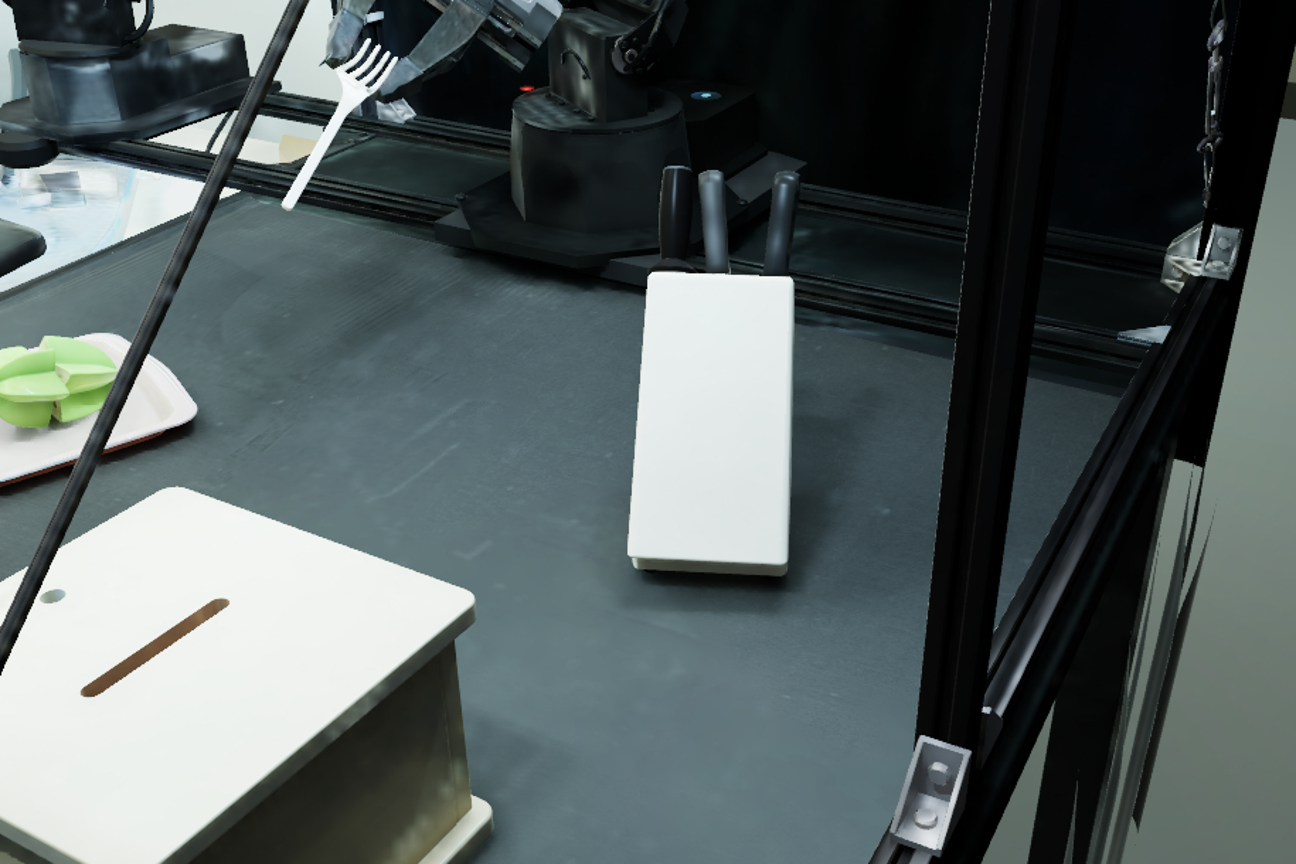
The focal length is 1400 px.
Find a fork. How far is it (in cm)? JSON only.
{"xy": [351, 88], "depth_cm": 76.4}
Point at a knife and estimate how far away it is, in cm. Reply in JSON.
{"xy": [776, 237], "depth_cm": 66.9}
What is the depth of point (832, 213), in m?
1.108
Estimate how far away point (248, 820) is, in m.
0.418
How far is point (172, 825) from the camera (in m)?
0.390
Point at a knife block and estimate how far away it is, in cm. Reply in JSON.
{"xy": [717, 377], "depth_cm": 66.0}
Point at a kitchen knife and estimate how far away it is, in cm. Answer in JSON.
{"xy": [710, 190], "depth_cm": 67.5}
